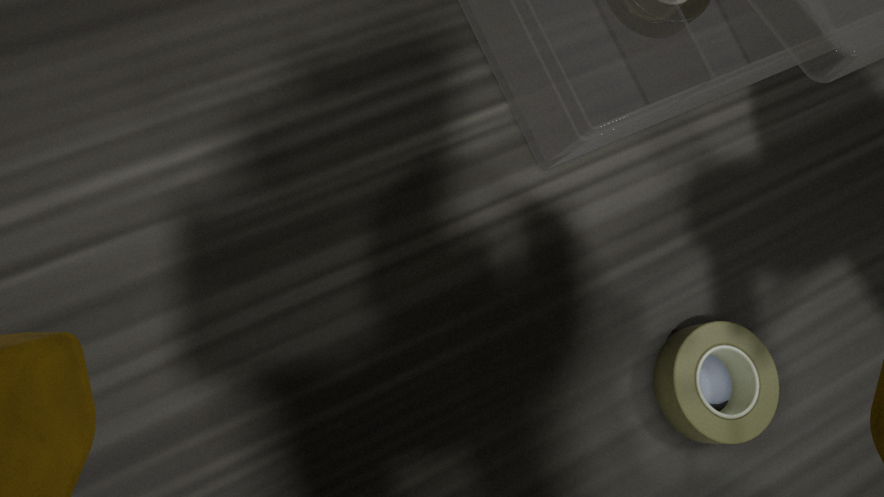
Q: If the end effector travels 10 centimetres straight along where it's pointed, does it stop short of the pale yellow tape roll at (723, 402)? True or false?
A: true
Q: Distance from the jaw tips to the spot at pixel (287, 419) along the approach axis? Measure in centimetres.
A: Something like 18.2 centimetres.
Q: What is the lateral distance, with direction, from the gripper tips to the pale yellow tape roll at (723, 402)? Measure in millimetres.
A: Probably 128 millimetres to the right.
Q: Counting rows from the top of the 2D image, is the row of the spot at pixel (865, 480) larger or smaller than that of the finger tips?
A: The row number is larger for the spot at pixel (865, 480).
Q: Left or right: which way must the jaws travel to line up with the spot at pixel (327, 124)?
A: My answer: left.
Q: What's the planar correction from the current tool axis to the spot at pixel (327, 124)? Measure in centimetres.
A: The gripper should go 5.5 centimetres to the left and 3.4 centimetres down.
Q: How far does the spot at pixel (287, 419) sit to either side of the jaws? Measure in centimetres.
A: Probably 6.7 centimetres to the left.
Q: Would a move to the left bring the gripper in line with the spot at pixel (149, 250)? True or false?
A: true
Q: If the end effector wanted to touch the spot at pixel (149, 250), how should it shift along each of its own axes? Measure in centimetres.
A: Using the gripper's own axes, the move from the fingertips to the spot at pixel (149, 250) is 12.2 centimetres to the left, 7.2 centimetres down and 20.8 centimetres forward.
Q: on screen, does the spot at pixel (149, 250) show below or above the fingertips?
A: In the image, the spot at pixel (149, 250) is above the fingertips.
